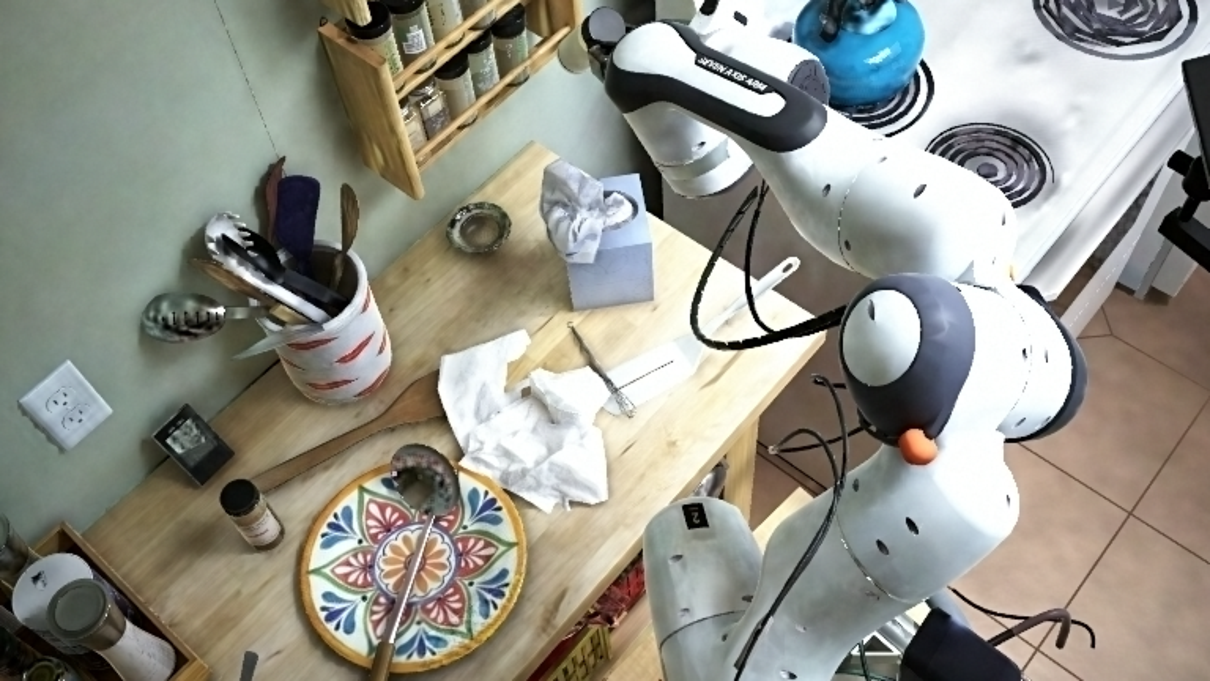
<question>What is the longest dimension of the small black timer at <188, 443>?</question>
<answer>about 0.3 feet</answer>
<question>How long is the white tissue at <567, 186>?</question>
<answer>about 0.4 feet</answer>
<question>The white tissue at <567, 186> less wide than 0.56 feet?</question>
<answer>yes</answer>
<question>What is the depth value of the white tissue at <567, 186>?</question>
<answer>about 5.0 feet</answer>
<question>the small black timer at <188, 443> broader than 0.3 feet</question>
<answer>no</answer>
